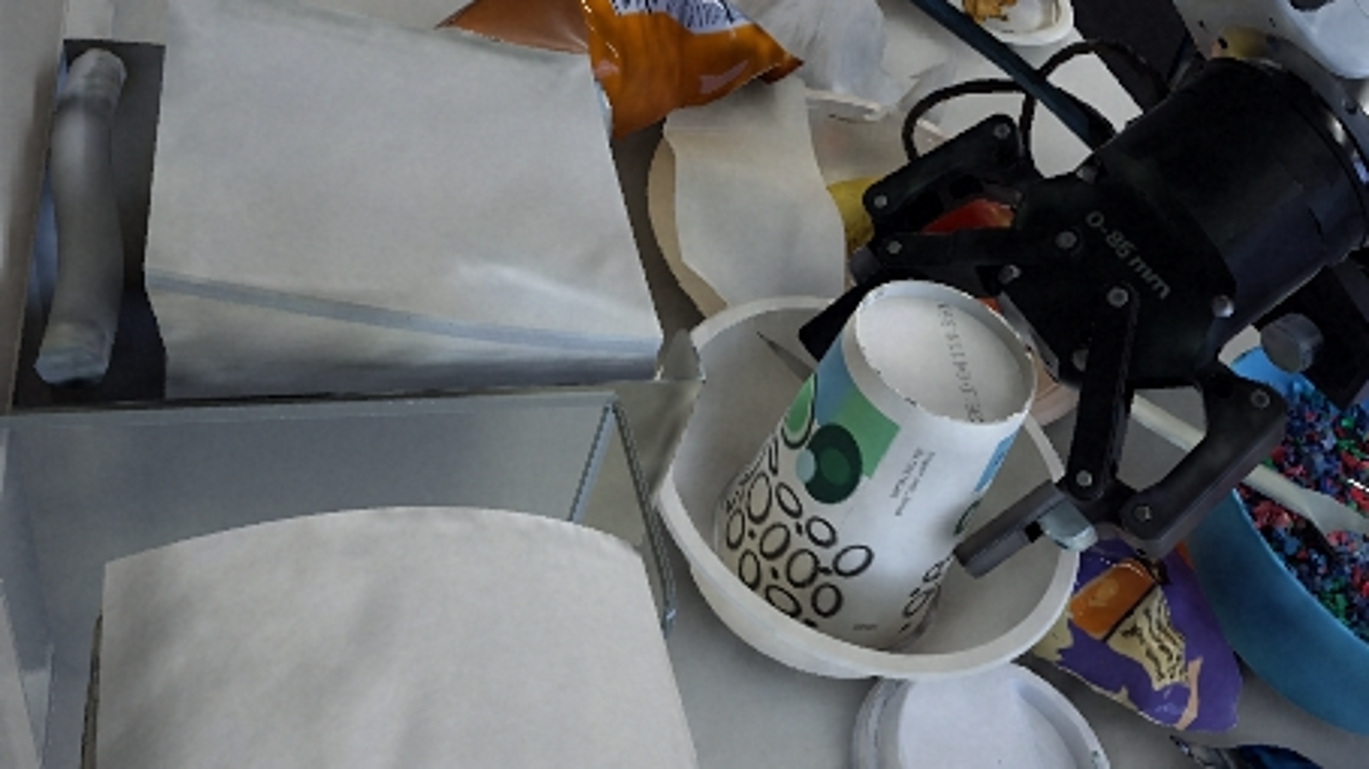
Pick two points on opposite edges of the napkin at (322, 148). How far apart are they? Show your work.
Real size ≈ 12.5 cm
Edge pixels: (159, 121), (623, 198)
Size in the image = √((623 − 159)² + (198 − 121)²) = 470 px
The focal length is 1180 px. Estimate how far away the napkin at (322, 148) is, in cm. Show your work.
Depth = focal length × real size ÷ size in the image = 1180 × 12.5 ÷ 470 = 31.4 cm
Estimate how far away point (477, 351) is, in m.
0.305
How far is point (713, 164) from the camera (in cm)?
50.7
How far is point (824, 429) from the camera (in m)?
0.362
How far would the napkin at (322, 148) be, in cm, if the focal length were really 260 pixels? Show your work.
Depth = focal length × real size ÷ size in the image = 260 × 12.5 ÷ 470 = 6.9 cm
